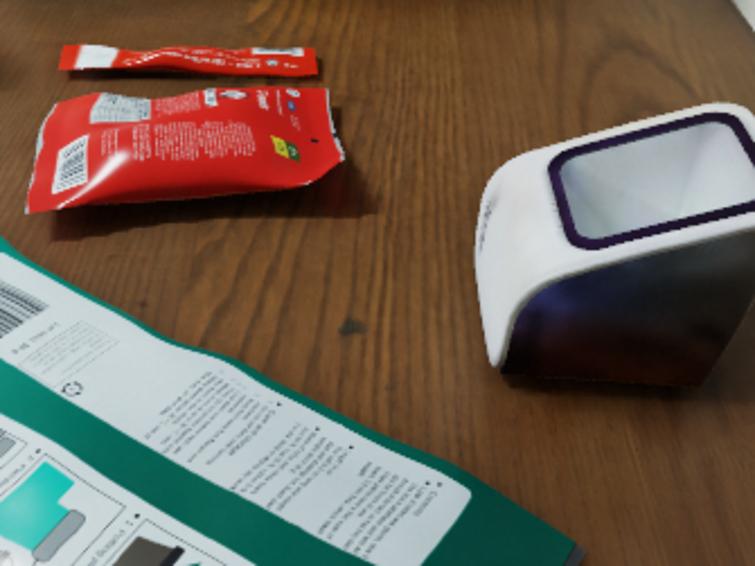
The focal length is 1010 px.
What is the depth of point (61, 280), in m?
0.44
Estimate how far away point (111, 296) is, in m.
0.45
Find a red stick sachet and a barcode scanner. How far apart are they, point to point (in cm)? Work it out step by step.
Red stick sachet: pixel (231, 62), depth ≈ 61.2 cm
Barcode scanner: pixel (695, 235), depth ≈ 37.3 cm
Offset across the image ≈ 23.6 cm
Depth offset = 61.2 - 37.3 = 23.9 cm
Distance = √(offset across the image² + depth offset²) = √(23.6² + 23.9²) = 33.6 cm
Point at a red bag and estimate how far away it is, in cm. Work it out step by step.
Position in the image: (194, 152)
Opposite edges: (36, 155), (332, 129)
Span in the image = √((332 - 36)² + (155 - 129)²) = 297 px
True span ≈ 15.6 cm
Depth = focal length × true span / span in the image = 1010 × 15.6 / 297 = 53.1 cm
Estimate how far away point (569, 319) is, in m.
0.39
